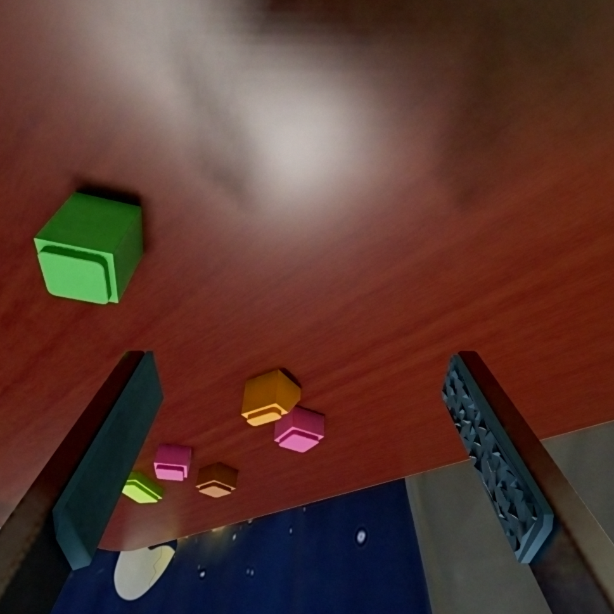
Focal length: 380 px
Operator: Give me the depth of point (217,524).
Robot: About 592 mm
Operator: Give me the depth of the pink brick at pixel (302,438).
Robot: About 319 mm
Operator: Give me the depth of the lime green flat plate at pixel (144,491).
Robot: About 450 mm
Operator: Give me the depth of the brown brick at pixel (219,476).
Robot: About 411 mm
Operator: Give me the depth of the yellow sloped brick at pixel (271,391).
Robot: About 278 mm
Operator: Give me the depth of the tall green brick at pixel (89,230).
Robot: About 166 mm
